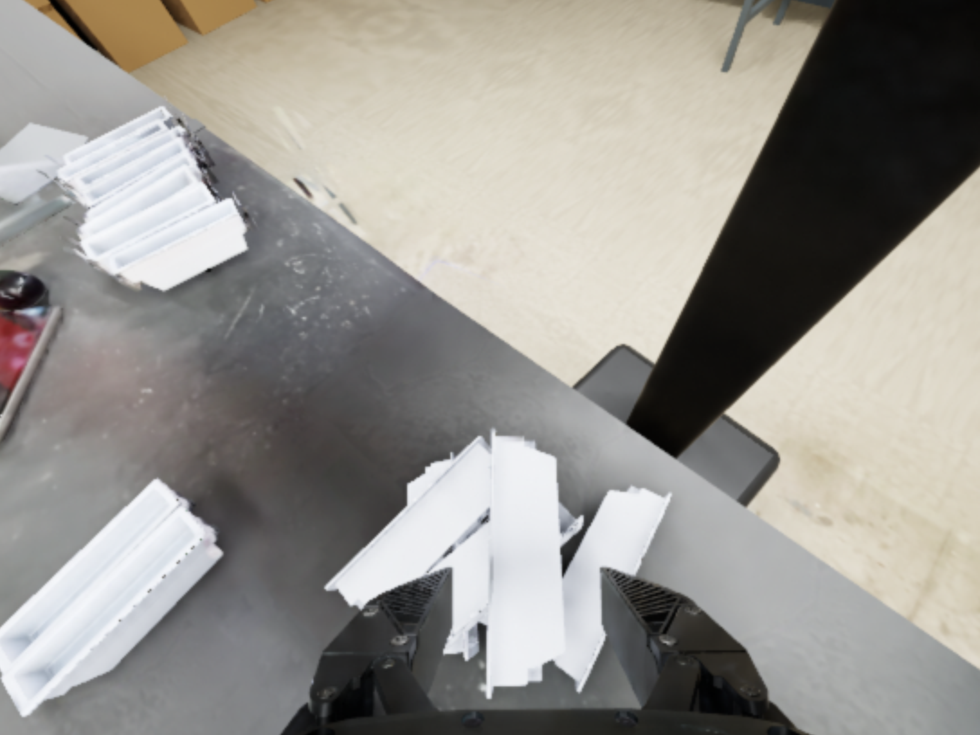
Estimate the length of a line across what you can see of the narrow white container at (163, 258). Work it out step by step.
Physical span ≈ 15.5 cm
Edges: (115, 280), (253, 219)
Apparent span = √((253 − 115)² + (280 − 219)²) = 151 px
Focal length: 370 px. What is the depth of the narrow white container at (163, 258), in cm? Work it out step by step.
Depth = focal length × physical span ÷ apparent span = 370 × 15.5 ÷ 151 = 38.0 cm
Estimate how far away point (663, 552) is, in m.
0.274
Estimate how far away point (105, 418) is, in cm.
36.0
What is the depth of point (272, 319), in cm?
39.4
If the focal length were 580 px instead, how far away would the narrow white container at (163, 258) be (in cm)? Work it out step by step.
Depth = focal length × physical span ÷ apparent span = 580 × 15.5 ÷ 151 = 59.5 cm
